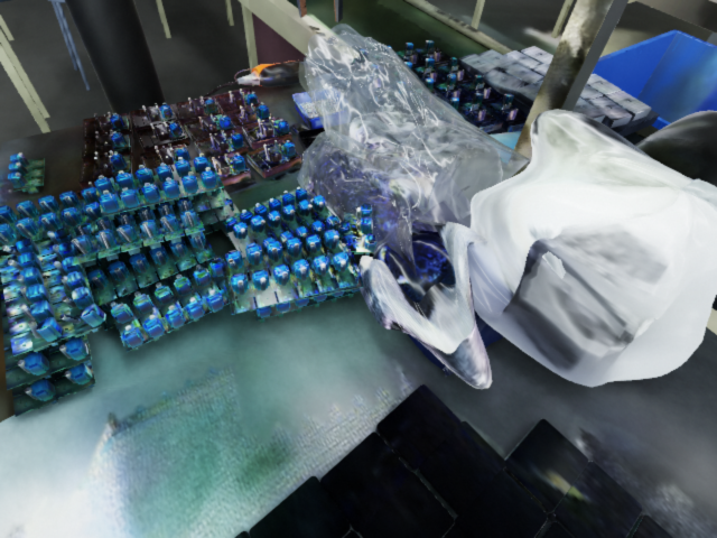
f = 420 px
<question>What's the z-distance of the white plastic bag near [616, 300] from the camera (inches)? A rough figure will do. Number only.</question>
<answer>20</answer>
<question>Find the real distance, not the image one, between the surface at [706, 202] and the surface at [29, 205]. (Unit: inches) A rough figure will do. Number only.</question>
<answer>36</answer>
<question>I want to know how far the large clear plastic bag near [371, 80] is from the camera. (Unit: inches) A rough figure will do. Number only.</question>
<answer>32</answer>
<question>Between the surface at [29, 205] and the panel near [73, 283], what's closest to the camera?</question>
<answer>panel near [73, 283]</answer>
